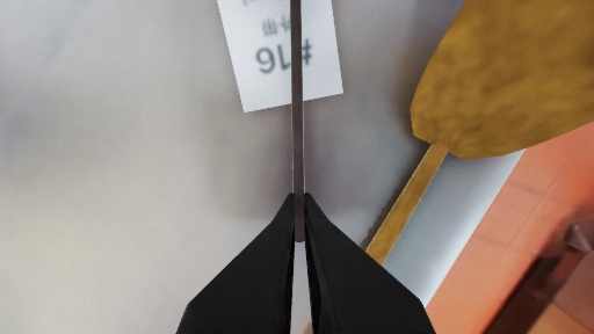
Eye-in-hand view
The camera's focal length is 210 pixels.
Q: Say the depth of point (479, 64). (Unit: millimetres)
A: 91
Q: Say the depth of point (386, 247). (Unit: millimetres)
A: 127
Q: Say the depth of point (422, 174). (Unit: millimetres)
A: 120
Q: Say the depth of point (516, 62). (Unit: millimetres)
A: 87
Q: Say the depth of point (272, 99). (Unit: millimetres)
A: 117
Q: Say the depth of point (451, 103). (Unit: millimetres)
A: 106
